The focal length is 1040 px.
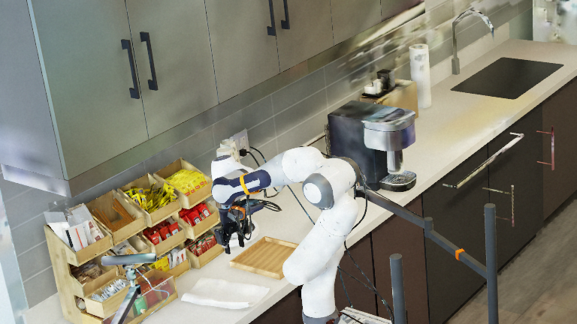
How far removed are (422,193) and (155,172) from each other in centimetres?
127.0

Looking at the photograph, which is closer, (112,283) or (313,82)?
(112,283)

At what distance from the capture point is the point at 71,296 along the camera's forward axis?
3.684 metres

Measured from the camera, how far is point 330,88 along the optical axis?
16.136 ft

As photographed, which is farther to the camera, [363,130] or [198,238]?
[363,130]

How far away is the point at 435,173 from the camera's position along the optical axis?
460.7 cm

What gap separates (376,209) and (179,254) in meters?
0.882

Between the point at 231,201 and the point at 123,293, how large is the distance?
53.5 centimetres

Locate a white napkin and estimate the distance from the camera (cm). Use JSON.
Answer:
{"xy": [249, 295], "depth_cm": 379.5}

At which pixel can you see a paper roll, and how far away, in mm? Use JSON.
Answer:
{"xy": [419, 76], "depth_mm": 5294}

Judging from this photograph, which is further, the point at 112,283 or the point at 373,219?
the point at 373,219

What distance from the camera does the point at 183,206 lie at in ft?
12.877

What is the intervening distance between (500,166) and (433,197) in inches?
25.69

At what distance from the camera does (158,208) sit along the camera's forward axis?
3806 mm

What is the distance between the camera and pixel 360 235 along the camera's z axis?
165.04 inches

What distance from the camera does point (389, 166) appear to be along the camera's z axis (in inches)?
176.39

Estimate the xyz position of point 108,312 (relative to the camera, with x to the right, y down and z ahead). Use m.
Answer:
(-0.621, 0.519, 3.574)

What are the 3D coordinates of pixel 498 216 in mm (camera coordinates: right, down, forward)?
(1061, 275, 5237)

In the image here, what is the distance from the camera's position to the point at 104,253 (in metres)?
3.754
